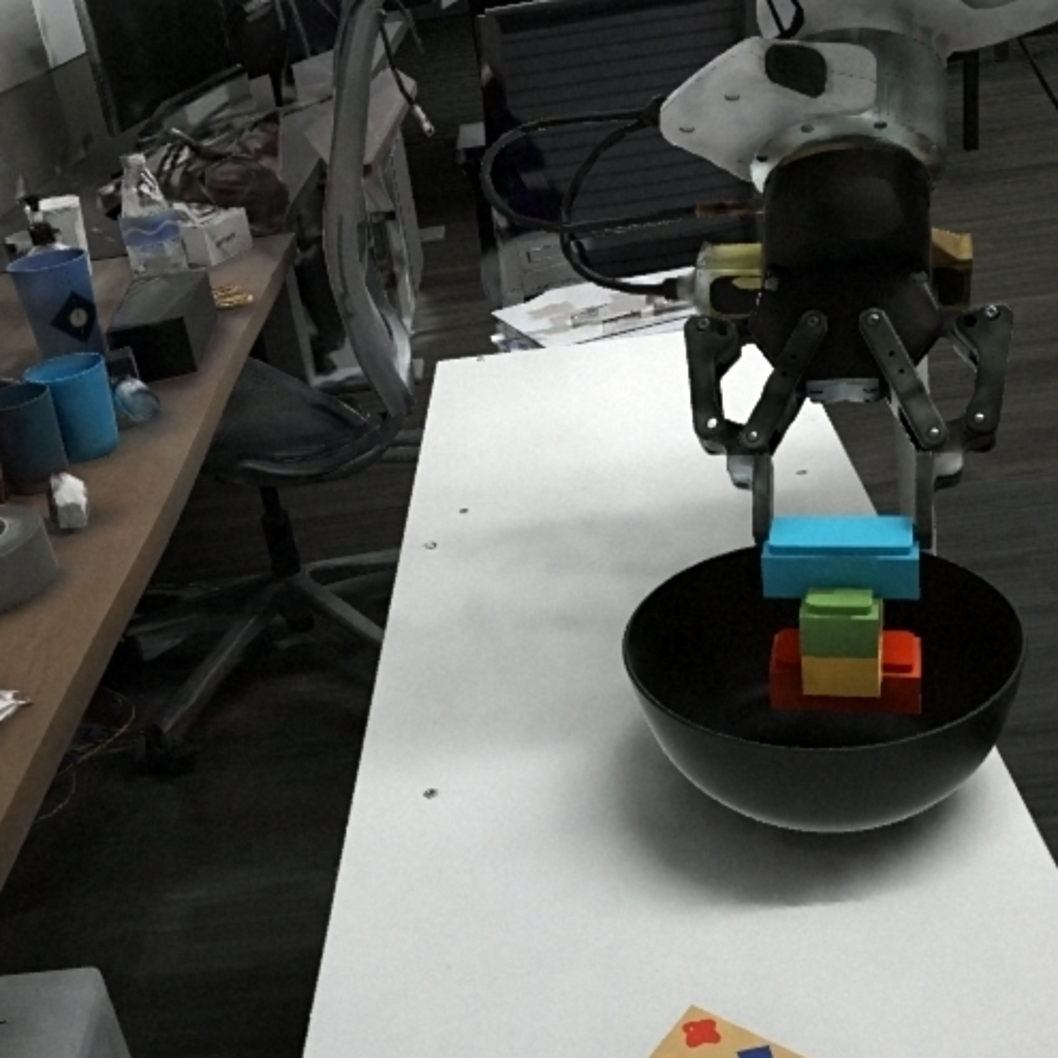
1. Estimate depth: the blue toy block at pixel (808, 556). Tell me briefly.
Around 566 mm.
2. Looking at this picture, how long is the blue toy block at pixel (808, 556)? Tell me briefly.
Probably 63 mm.
